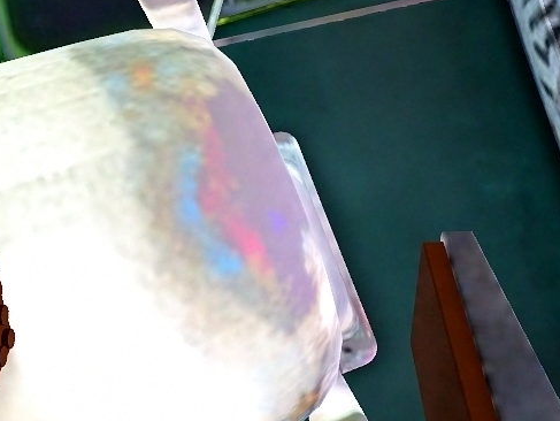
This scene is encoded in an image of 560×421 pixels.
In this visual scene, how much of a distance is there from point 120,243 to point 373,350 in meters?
0.183

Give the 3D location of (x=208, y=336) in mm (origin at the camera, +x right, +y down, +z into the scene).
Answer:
(-13, 23, 135)

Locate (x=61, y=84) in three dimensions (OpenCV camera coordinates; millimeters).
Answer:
(-42, -24, 145)

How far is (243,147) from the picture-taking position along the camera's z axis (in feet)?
0.468

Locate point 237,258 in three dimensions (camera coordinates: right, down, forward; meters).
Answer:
(-0.008, 0.009, 0.136)

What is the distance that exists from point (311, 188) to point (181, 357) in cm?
17.7

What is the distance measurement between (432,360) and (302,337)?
1.91 inches

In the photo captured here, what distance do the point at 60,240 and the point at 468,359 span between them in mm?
72

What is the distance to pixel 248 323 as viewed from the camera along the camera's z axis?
0.453 ft

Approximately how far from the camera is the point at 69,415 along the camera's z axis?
12.8cm

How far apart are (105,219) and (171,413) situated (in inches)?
1.48

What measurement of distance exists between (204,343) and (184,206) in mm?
25

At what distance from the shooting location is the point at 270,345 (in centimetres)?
14.2

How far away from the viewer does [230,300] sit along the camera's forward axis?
136 millimetres

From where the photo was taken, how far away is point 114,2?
321 millimetres

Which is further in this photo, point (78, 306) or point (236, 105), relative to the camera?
point (236, 105)

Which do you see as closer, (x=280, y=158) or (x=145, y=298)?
(x=145, y=298)

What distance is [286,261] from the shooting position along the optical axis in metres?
0.142

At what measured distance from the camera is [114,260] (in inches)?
5.09

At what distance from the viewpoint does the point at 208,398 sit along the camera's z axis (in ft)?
0.458
